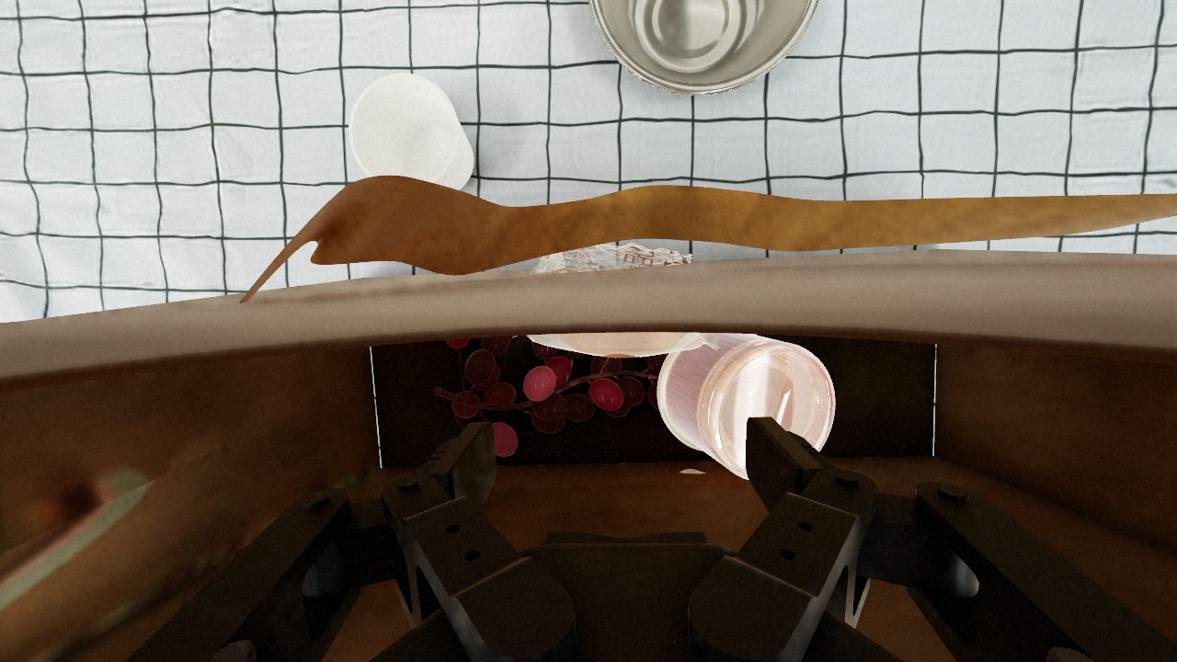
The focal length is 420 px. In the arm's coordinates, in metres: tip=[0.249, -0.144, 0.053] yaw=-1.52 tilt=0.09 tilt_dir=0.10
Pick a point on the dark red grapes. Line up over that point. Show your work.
Dark red grapes: pixel (542, 386)
Spot straight below the gripper: (615, 375)
Offset right in the image ≈ -0.043 m
Offset up in the image ≈ -0.003 m
Image right, in the arm's axes = (cos(yaw), sin(yaw)) = (cos(-1.52), sin(-1.52)) = (0.051, -0.999)
Image up, in the arm's axes = (-sin(yaw), cos(yaw)) = (0.999, 0.051)
Move = offset right × image right + offset up × image up = -0.043 × (0.051, -0.999) + (-0.003) × (0.999, 0.051) = (-0.005, 0.043) m
Target = tip + move = (0.249, -0.144) + (-0.005, 0.043) = (0.244, -0.101) m
Length of the move = √((-0.005)² + 0.043²) = 0.043 m
Already lined up (within 0.02 m)? 0.043 ≥ 0.02, so no
